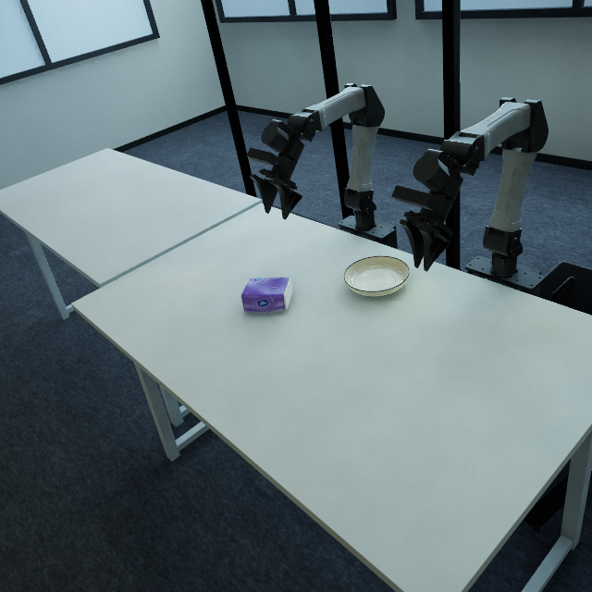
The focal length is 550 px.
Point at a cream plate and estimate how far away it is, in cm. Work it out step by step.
Position in the image: (362, 278)
Endpoints: (344, 276), (408, 276)
Apparent span = 408 − 344 = 64 px
Actual span ≈ 18.0 cm
Distance from the camera = focal length × actual span / apparent span = 550 × 18.0 / 64 = 154.7 cm
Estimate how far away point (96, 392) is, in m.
2.556
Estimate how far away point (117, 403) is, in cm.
246.8
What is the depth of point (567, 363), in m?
1.170
